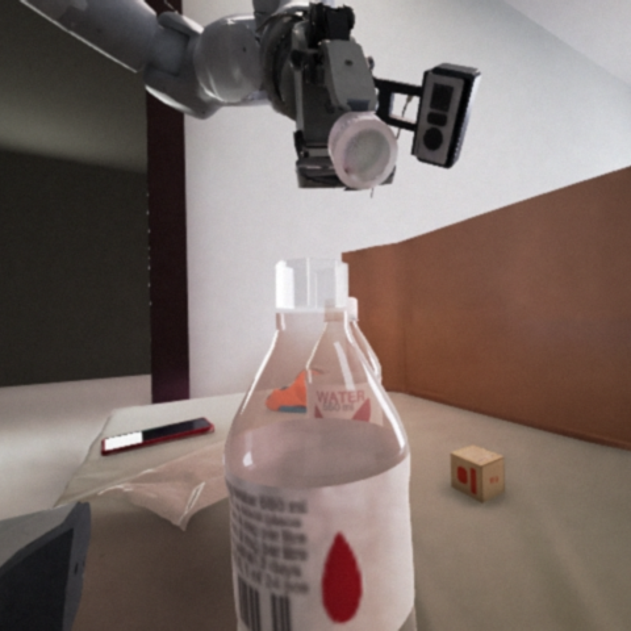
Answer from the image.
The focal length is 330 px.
> If you want to line up with the small tan cube box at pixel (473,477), is it a left or a right move?
A) right
B) left
A
> Please say if the spot at pixel (422,117) is on the left or right of the tool.
A) left
B) right
B
> Does the off-white textured sheet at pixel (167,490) appear on the left or right relative to the tool tip?
A) right
B) left
B
> Compute the distance from the fingertips to the clear water bottle seen at (349,530).
A) 8.8cm
B) 5.3cm
C) 1.9cm
D) 3.2cm
C
> Give the up/down error between the gripper's forward axis and the spot at pixel (275,627), measured in the wrist camera view.
A) up by 3.8cm
B) down by 3.8cm
B
> how much do we shift the wrist sideways to center the fingers on the spot at pixel (275,627)
A) right by 2.4cm
B) left by 2.4cm
B
> which way to nudge the arm for the spot at pixel (337,153), left or right
A) right
B) left
B
